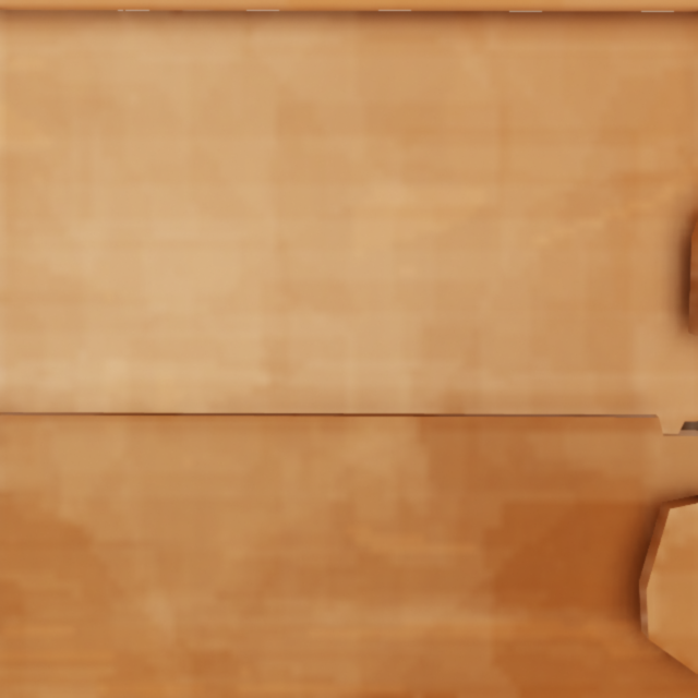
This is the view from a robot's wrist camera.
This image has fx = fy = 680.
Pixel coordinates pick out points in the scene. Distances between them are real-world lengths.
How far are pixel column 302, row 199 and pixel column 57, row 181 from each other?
1.1 inches
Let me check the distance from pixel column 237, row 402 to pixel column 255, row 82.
1.5 inches
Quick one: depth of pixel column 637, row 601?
3.7 inches
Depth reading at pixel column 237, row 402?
3.4 inches
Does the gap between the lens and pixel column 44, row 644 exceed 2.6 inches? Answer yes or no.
Yes
